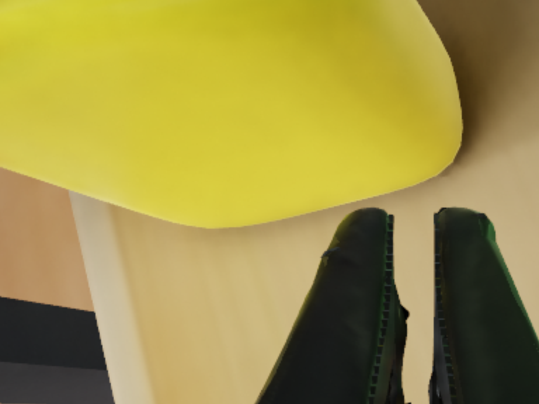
The side of the gripper that point <160, 46> is on is the left.
The forward offset of point <160, 46> from the gripper's fingertips along the approach axis is 117 mm.
Point <421, 400> sits 369 mm from the camera.
